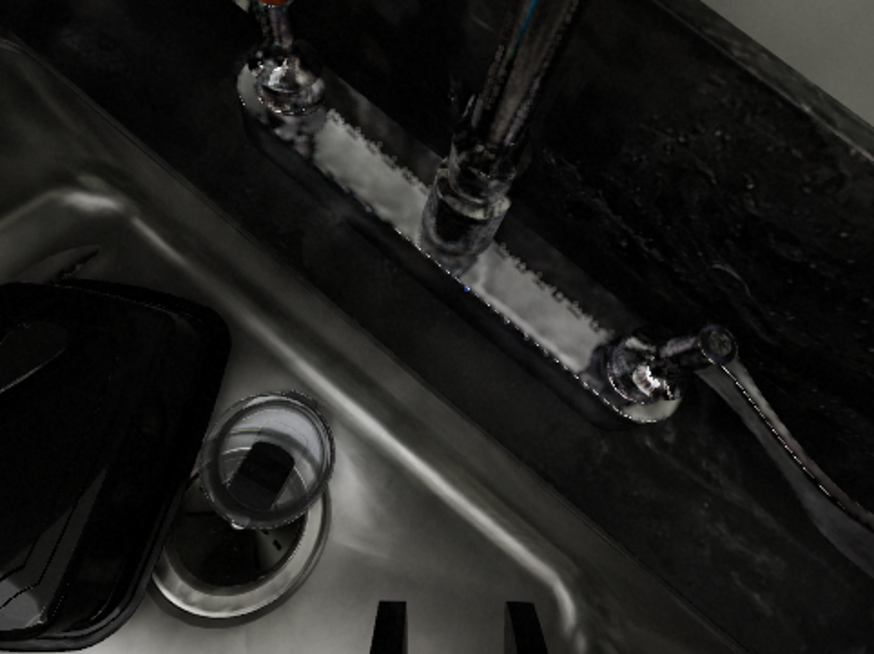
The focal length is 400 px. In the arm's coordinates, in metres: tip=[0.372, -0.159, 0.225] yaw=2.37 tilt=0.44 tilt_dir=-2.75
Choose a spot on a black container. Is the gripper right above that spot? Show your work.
Black container: at (57, 377)
Where the gripper would land: (393, 517)
Offset right in the image: about -0.205 m
Offset up in the image: about 0.086 m
Image right, in the arm's axes = (cos(yaw), sin(yaw)) = (cos(2.37), sin(2.37)) = (-0.717, 0.697)
Image up, in the arm's axes = (-sin(yaw), cos(yaw)) = (-0.697, -0.717)
Move = offset right * image right + offset up * image up = -0.205 * (-0.717, 0.697) + 0.086 * (-0.697, -0.717) = (0.087, -0.205) m
Target = tip + move = (0.372, -0.159) + (0.087, -0.205) = (0.459, -0.364) m
Length of the move = sqrt(0.087^2 + (-0.205)^2) = 0.223 m
Lined up (within 0.02 m)? 0.223 >= 0.02, so no
